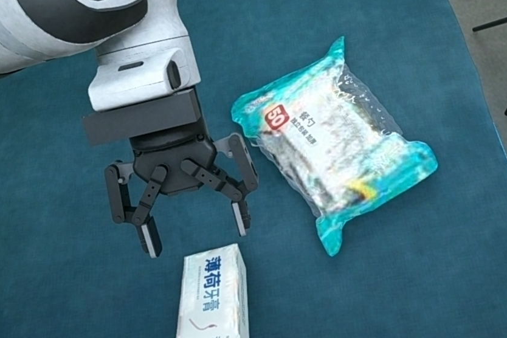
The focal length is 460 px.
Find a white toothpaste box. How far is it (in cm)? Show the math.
Pixel: (211, 323)
Edge pixels: (180, 297), (247, 297)
Apparent span = 247 - 180 = 67 px
Actual span ~ 6.8 cm
Depth = focal length * actual span / apparent span = 460 * 6.8 / 67 = 46.7 cm
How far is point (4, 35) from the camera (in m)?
0.331
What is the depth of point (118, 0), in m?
0.352
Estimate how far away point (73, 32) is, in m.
0.331
